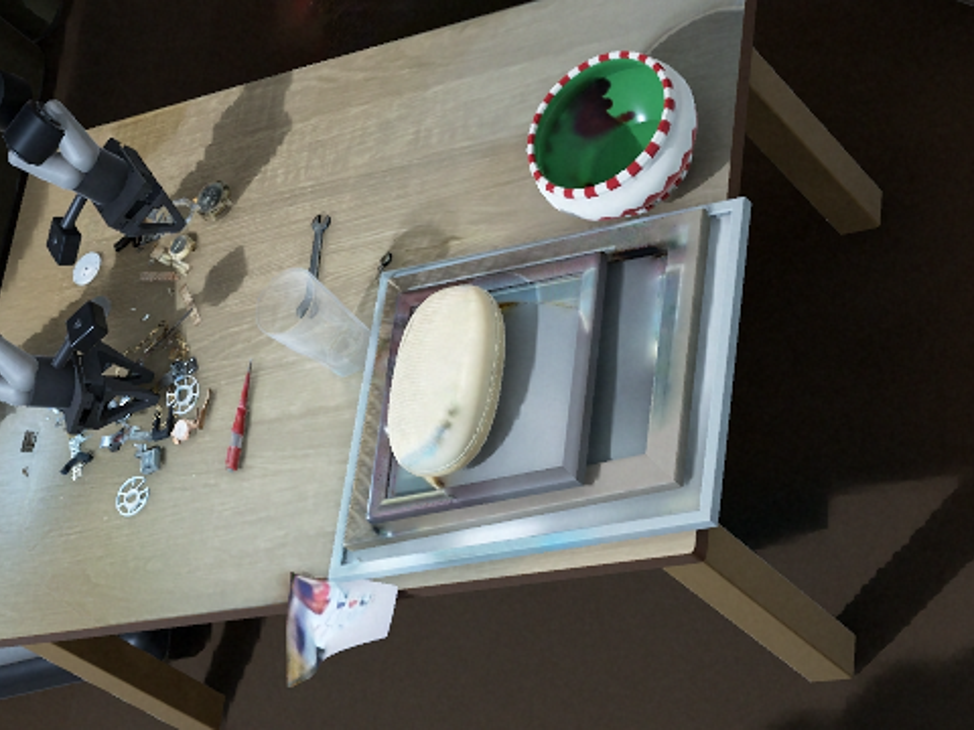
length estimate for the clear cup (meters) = 0.13
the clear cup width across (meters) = 0.07
